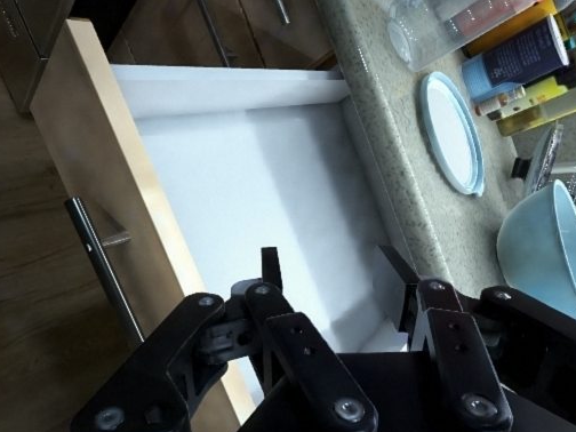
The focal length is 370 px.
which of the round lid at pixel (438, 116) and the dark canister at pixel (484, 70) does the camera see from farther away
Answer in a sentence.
My answer is the dark canister.
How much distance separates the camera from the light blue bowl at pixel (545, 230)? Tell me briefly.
Close to 0.529 m.
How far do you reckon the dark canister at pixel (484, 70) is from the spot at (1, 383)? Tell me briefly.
Roughly 1.174 m in a straight line.
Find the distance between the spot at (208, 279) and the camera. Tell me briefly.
0.363 m or so.
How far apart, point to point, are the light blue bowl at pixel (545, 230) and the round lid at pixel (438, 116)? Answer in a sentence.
That's roughly 0.217 m.
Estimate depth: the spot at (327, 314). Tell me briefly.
About 0.478 m from the camera.
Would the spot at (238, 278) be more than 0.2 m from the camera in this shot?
yes
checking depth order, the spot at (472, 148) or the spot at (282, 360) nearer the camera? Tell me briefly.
Going with the spot at (282, 360).
